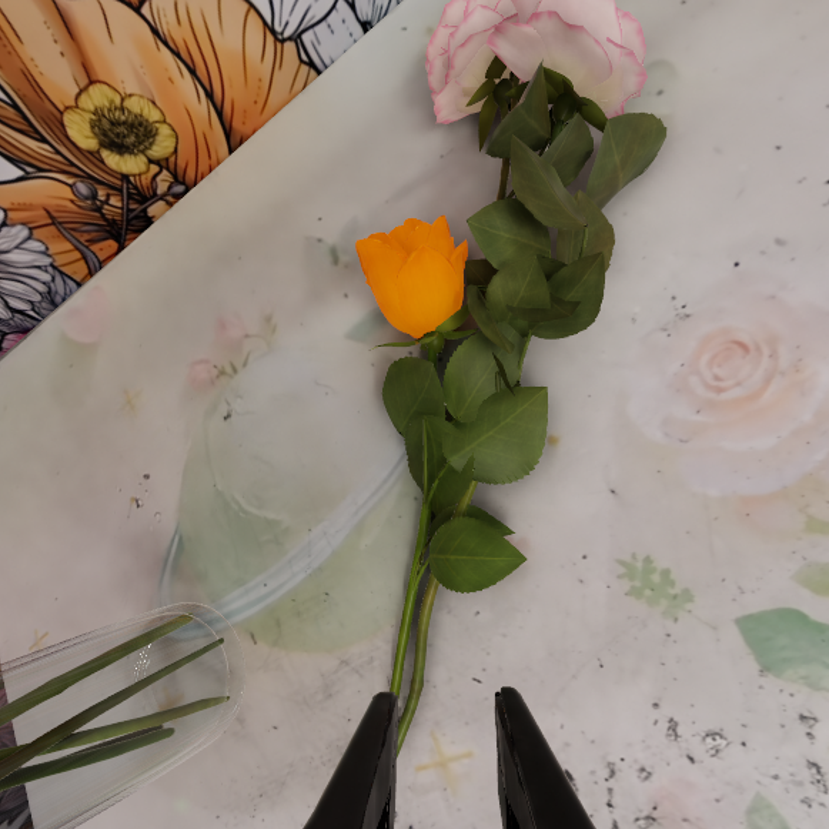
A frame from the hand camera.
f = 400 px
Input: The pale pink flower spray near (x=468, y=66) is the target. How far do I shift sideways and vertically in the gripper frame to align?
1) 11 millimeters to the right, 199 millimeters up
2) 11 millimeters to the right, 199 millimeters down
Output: 1)
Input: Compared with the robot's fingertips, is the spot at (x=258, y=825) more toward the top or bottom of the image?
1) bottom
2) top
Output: 1)
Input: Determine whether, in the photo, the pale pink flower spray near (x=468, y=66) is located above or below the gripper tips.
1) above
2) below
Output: 1)
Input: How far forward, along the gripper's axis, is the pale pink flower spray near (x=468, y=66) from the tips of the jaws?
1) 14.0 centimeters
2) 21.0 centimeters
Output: 2)
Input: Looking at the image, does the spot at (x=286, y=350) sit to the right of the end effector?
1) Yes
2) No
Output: 2)
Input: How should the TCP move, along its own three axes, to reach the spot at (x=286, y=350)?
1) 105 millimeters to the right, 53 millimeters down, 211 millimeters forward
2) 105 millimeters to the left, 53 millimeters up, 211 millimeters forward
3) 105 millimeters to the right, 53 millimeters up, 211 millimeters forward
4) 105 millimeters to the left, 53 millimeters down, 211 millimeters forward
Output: 2)
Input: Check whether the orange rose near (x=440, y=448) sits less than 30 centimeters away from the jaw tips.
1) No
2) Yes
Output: 2)
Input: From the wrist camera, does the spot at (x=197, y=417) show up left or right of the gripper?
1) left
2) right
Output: 1)
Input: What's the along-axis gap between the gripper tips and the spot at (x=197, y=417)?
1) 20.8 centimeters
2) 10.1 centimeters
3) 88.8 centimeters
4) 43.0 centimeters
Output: 1)
